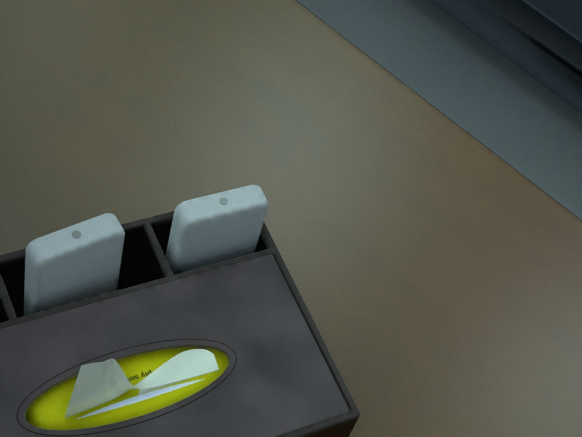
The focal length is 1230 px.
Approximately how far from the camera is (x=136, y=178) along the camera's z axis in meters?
0.88

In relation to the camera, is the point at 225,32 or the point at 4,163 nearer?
the point at 4,163

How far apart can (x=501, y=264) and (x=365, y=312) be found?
116 millimetres

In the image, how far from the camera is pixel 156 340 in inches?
27.34

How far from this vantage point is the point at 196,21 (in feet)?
3.21

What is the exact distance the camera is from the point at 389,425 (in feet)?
2.63

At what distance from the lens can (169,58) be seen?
37.38 inches

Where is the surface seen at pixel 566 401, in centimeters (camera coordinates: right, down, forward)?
(18.8, 12.5, 83.9)

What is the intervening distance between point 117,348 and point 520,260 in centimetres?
34.4

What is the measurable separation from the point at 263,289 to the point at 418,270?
0.19 m

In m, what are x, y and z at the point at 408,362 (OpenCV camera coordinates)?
(0.080, 0.098, 0.833)

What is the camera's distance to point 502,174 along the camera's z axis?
0.95 meters

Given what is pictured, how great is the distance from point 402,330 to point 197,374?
0.20 m

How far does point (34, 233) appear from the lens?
835 millimetres

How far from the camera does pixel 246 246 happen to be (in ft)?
2.46

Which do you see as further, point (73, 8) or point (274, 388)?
point (73, 8)

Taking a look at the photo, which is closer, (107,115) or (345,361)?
(345,361)
